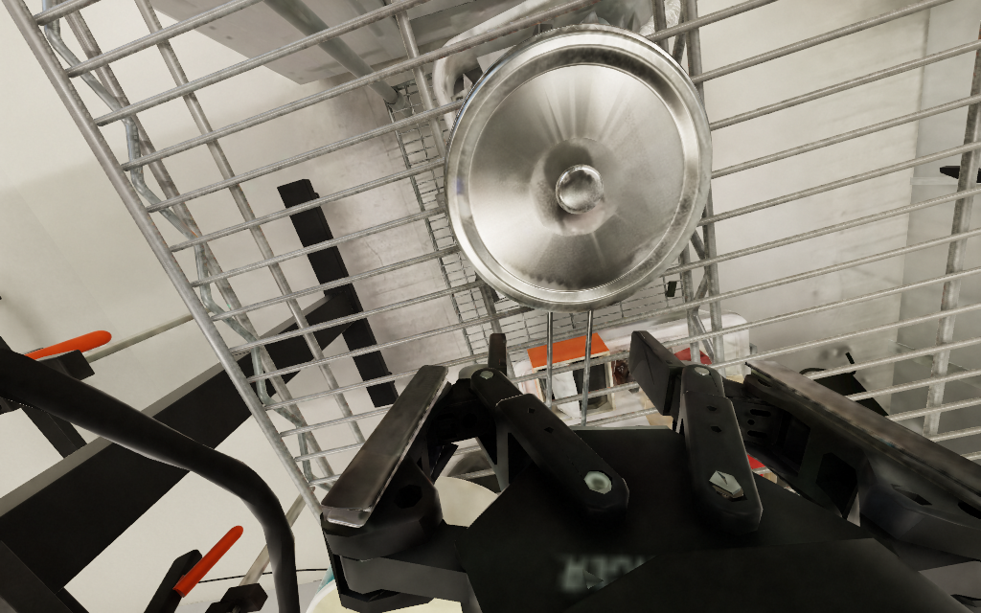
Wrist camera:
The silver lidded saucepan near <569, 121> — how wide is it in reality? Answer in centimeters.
9.7

